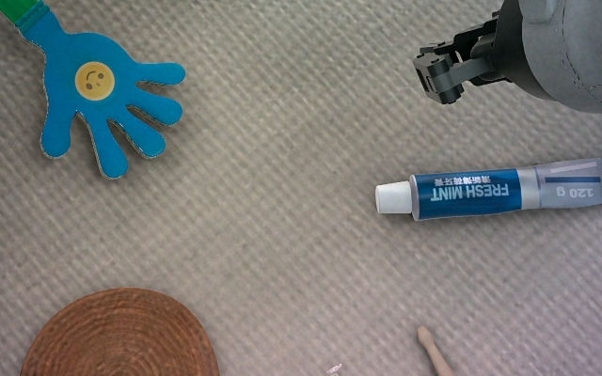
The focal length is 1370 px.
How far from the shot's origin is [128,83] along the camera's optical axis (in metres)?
1.131

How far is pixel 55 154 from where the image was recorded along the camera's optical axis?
43.84 inches

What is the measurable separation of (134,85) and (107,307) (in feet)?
0.607

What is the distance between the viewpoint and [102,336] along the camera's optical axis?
1.098m

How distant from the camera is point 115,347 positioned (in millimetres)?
1095

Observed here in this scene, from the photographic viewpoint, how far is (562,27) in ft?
2.199

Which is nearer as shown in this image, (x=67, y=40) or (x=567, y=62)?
(x=567, y=62)

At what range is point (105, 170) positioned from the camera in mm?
1122

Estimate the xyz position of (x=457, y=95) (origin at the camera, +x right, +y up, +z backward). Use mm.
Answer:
(89, 53, -780)

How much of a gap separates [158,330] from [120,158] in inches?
5.72

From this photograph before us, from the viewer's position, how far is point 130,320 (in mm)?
1102

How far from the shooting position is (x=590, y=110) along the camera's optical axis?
27.89 inches

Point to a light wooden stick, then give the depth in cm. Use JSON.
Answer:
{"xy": [423, 334], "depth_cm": 108.3}

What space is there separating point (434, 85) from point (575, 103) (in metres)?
0.101

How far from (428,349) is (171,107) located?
0.953ft

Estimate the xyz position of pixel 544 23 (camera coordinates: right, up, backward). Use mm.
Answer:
(122, 83, -688)

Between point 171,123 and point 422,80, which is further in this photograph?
point 171,123

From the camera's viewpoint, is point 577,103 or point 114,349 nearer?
point 577,103
